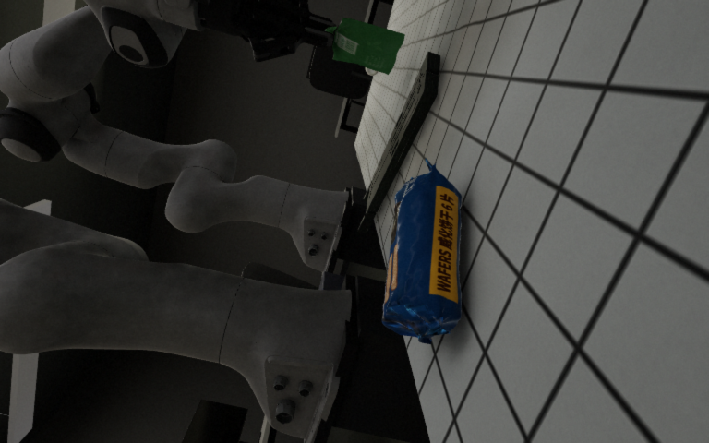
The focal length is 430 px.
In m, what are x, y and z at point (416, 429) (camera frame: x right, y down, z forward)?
(0.077, 0.258, 0.535)

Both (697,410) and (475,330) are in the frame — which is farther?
(475,330)

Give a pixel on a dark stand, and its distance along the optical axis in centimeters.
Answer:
(404, 137), 44.5 centimeters

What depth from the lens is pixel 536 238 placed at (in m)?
0.168

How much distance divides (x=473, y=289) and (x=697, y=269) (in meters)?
0.120

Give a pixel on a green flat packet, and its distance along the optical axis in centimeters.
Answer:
(362,45), 59.5 centimeters

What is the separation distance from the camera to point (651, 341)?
0.344 feet

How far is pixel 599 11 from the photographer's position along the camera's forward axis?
16.5 centimetres

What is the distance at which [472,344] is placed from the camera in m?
0.199

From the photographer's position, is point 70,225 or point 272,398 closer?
point 272,398

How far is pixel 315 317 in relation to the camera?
520 millimetres

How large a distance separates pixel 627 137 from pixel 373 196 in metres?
0.415

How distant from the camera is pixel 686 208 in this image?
10.5 cm

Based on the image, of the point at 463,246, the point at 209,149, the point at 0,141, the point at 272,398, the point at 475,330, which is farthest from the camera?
the point at 209,149

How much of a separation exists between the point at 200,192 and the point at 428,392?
799 mm

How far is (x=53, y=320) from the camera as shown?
425 millimetres

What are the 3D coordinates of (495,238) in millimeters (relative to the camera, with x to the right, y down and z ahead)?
(66, 8, 204)

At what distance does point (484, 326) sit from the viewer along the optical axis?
192mm

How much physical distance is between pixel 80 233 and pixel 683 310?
2.060 ft

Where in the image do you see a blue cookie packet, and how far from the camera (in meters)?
(412,310), 0.209 meters
